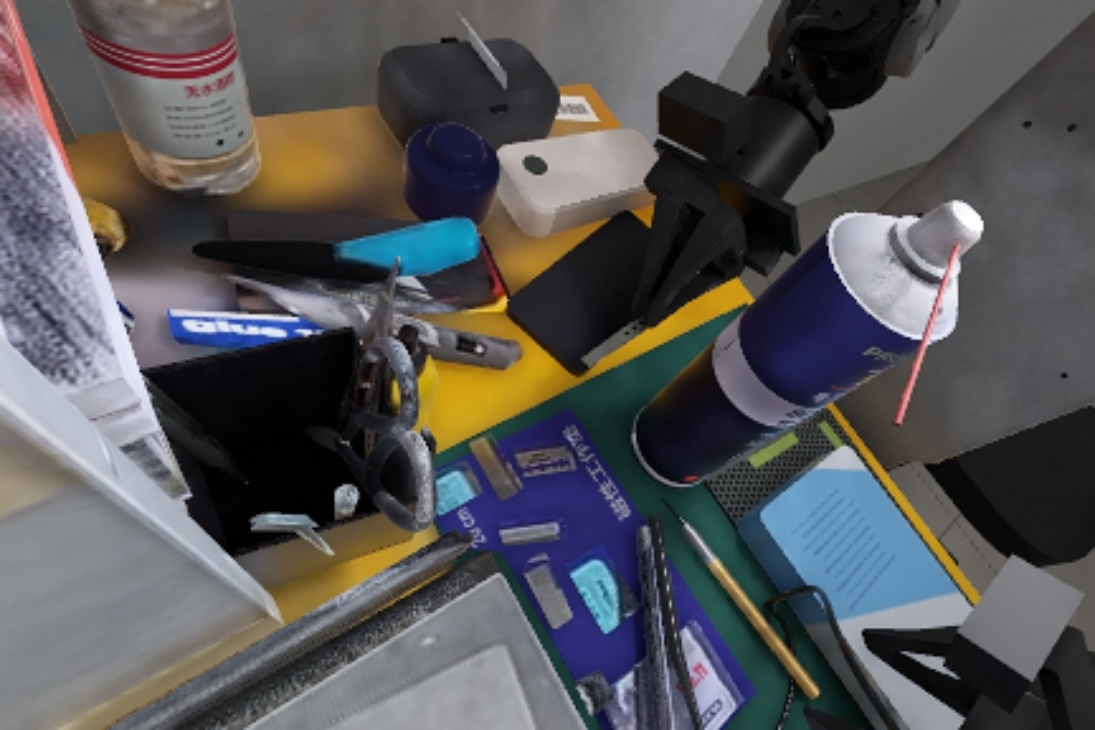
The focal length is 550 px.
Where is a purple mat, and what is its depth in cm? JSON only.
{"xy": [589, 652], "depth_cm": 30.2}
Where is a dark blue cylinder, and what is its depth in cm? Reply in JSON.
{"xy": [454, 168], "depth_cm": 37.3}
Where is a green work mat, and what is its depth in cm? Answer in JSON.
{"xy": [622, 386], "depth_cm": 39.6}
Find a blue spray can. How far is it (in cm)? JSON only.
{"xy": [870, 320], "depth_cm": 21.0}
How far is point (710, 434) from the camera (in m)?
0.31
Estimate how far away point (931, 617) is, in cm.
35.6
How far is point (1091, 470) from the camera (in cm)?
99.0
